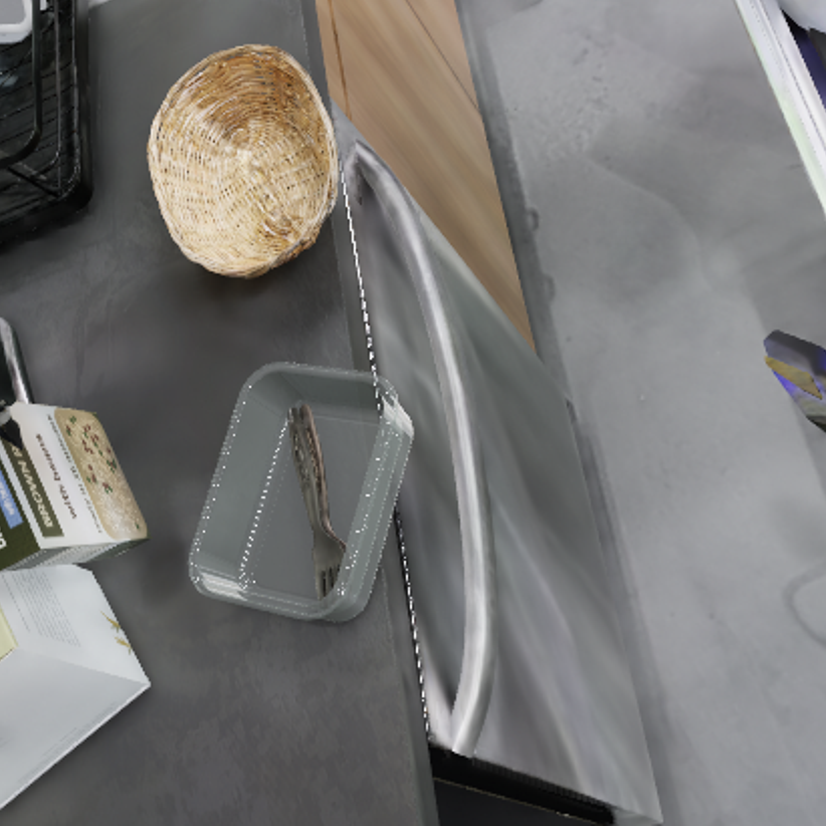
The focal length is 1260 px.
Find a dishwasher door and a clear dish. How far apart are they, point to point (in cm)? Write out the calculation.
Dishwasher door: pixel (519, 553), depth ≈ 122.0 cm
Clear dish: pixel (252, 503), depth ≈ 93.5 cm
Gap across the image ≈ 25.1 cm
Depth gap = 122.0 - 93.5 = 28.5 cm
Total distance = sqrt(gap across the image^2 + depth gap^2) = sqrt(25.1^2 + 28.5^2) = 38.0 cm
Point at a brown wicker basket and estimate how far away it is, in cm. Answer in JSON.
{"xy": [236, 141], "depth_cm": 109.5}
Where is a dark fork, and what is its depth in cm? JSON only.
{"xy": [302, 463], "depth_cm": 92.9}
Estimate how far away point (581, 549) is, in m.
1.50
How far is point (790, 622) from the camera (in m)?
1.58
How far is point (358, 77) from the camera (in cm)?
132.7
